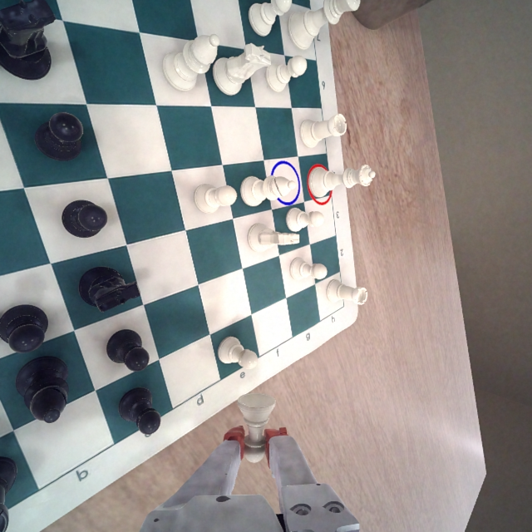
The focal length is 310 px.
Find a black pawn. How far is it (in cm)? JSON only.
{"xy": [72, 217], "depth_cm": 15.7}
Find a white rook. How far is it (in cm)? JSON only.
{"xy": [313, 131], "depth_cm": 25.9}
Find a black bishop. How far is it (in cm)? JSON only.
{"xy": [46, 405], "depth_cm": 13.2}
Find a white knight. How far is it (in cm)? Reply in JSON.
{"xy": [238, 68], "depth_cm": 19.7}
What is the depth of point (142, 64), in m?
0.181
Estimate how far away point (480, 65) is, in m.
1.441
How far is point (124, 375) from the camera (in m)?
0.190
